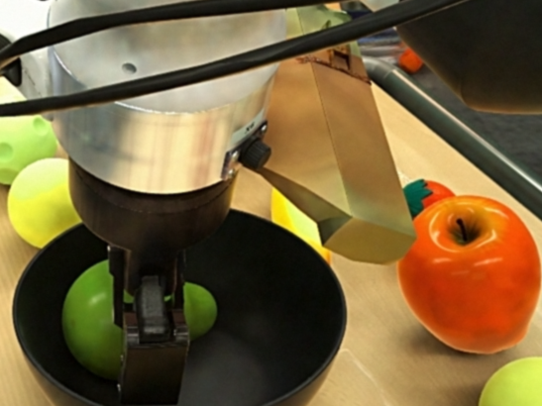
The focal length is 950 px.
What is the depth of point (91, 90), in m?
0.24
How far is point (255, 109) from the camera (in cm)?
34.4
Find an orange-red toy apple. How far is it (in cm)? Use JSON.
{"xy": [459, 296], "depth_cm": 49.1}
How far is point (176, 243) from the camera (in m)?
0.40
